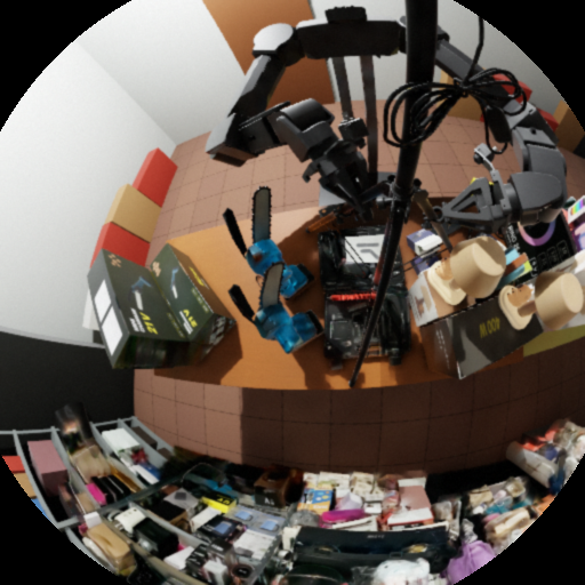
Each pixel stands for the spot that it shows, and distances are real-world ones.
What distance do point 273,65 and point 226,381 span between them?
0.948m

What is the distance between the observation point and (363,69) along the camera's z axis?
477mm

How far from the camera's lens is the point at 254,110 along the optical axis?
0.476 m

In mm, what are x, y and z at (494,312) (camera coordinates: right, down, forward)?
(403, 40, 334)

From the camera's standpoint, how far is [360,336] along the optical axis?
59.7cm

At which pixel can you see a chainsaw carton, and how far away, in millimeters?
[129, 295], 517 millimeters

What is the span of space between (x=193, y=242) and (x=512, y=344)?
3.512ft

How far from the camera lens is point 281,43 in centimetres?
34.2

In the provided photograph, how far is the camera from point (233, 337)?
0.720m

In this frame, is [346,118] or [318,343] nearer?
[346,118]

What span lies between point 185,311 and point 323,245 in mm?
469

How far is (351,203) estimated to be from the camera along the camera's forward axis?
0.334 metres

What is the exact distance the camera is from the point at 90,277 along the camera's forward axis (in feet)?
1.728

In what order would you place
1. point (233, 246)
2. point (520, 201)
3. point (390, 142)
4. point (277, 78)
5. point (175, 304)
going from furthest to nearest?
point (233, 246) → point (175, 304) → point (277, 78) → point (520, 201) → point (390, 142)

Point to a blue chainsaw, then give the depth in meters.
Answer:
[261, 209], 0.391 meters

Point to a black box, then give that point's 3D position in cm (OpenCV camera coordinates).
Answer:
(472, 327), at (34.6, 6.7, 34.4)

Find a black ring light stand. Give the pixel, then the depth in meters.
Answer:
(417, 79), 0.091 meters

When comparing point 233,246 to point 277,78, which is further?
point 233,246

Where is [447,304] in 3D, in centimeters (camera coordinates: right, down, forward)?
(32.1, 2.5, 40.2)

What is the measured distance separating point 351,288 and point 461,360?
363mm

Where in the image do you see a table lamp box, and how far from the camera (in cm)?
(419,299), 50.0 cm

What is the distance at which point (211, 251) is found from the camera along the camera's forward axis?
0.831 metres
